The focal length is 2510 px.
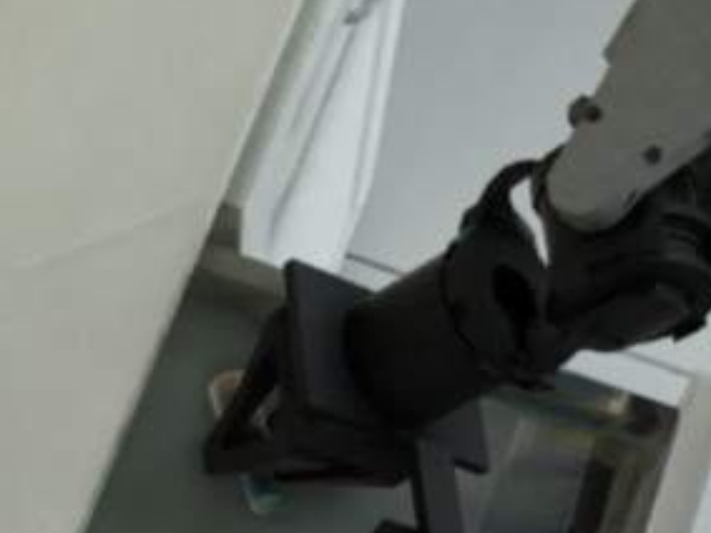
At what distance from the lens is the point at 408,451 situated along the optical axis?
3.164 ft

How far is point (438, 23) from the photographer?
2165 mm

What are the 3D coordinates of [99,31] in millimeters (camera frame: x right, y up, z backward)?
(-110, 101, -1074)

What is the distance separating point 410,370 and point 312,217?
2.140 ft

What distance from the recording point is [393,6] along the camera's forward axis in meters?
1.65

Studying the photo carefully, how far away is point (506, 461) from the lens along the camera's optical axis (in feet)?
3.54

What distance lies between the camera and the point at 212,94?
1067mm

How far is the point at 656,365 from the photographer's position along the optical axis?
2.06 meters

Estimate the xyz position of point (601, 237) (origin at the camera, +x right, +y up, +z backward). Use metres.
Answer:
(0.087, 0.010, -0.895)

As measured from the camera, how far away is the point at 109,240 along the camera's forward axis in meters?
1.04

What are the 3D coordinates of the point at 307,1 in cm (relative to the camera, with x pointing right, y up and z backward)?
(-2.1, 11.8, -111.5)

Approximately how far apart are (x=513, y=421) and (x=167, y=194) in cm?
18.1

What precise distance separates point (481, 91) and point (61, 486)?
1192 mm

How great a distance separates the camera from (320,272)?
0.99m

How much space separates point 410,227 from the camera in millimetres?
2089
